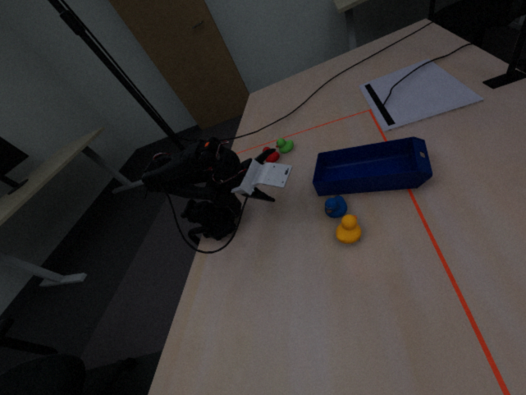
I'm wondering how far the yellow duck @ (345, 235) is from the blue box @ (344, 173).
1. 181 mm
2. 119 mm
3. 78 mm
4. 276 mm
1
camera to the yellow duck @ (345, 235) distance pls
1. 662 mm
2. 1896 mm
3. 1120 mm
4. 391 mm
4
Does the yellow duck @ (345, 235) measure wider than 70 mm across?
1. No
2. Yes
1
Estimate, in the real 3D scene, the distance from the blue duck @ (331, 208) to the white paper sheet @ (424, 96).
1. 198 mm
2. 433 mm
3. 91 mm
2
